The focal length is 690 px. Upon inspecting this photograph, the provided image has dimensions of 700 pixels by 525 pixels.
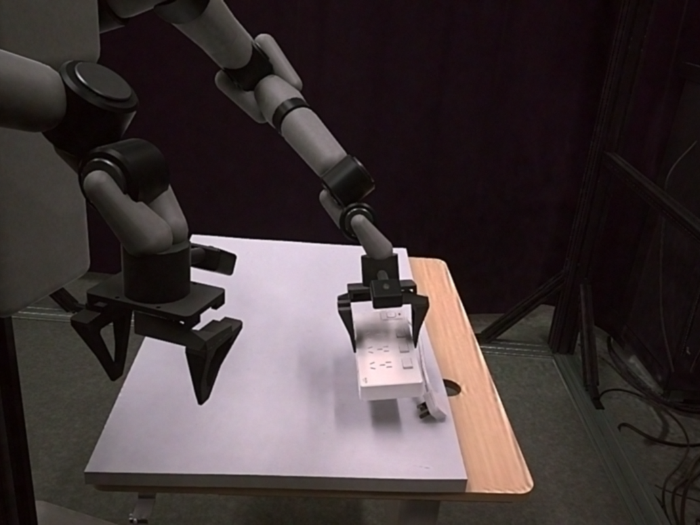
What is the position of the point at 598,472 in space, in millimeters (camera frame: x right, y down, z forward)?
(701, 593, 1935)

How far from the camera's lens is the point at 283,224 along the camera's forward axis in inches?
99.32

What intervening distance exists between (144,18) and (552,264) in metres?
1.735

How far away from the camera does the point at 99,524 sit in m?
1.375

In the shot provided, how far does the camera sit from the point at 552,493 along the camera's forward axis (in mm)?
1845

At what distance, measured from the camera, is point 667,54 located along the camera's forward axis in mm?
2248

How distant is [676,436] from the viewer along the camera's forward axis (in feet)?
6.954

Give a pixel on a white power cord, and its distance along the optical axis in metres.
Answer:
(436, 404), 1.009 metres

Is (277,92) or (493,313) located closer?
(277,92)

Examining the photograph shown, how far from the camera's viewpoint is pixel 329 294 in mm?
1392

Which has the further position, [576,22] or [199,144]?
[199,144]

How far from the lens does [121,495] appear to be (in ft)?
5.672

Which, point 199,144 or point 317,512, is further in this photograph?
point 199,144

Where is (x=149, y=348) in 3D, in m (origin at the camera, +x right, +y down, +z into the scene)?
(-0.330, 0.141, 1.155)

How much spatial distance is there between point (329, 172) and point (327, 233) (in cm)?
148.3

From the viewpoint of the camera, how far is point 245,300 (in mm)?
1339

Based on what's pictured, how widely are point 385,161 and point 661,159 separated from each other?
92.4 cm

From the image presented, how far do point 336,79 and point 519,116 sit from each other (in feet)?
2.101

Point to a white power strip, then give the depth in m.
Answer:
[381, 378], 0.970 m
